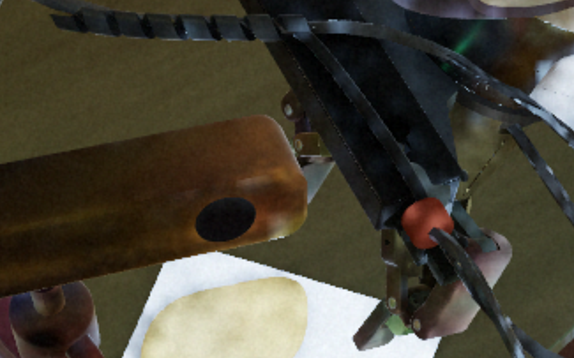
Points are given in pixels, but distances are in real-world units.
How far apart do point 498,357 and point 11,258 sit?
1.388 feet

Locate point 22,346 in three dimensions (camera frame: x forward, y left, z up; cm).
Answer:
(45.5, 8.8, -5.6)

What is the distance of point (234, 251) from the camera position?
0.812 m

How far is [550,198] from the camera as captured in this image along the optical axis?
83.8cm

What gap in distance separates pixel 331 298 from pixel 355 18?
272mm

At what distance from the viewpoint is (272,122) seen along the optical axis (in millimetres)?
446

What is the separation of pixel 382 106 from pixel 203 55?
0.374 meters

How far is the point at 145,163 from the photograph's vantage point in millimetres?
429

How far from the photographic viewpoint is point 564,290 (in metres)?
0.803

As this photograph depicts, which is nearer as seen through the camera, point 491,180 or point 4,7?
point 491,180

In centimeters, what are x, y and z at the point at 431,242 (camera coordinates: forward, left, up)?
(50.1, -5.3, -2.3)

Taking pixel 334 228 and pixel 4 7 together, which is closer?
pixel 334 228

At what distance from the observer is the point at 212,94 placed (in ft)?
2.869

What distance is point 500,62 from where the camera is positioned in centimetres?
55.1

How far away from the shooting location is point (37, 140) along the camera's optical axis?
2.794 feet

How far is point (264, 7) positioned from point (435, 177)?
104mm

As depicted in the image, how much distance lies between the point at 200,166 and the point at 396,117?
0.126 metres

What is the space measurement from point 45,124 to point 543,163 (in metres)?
0.384

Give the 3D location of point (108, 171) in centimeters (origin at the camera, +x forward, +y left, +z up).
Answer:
(42.6, 5.5, 0.2)

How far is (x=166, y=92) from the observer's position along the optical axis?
87.4cm
